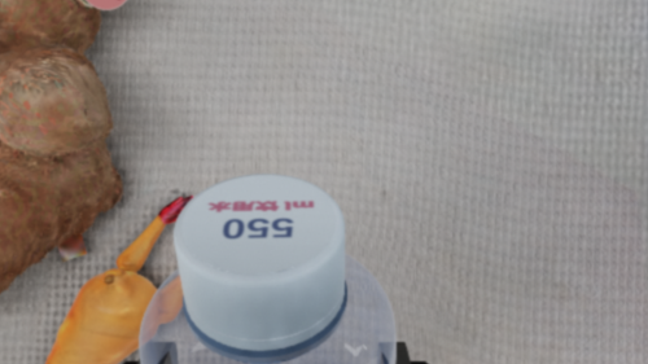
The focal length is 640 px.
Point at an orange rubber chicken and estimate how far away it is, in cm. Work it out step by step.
Location: (108, 323)
Edges: (68, 313), (130, 353)
Size in the image = sqrt((130 - 68)**2 + (353 - 313)**2) = 74 px
Actual size ~ 6.4 cm
Distance from the camera = focal length * actual size / size in the image = 640 * 6.4 / 74 = 55.4 cm
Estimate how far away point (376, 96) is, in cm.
61.8
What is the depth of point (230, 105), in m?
0.62
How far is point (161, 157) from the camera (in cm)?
61.0
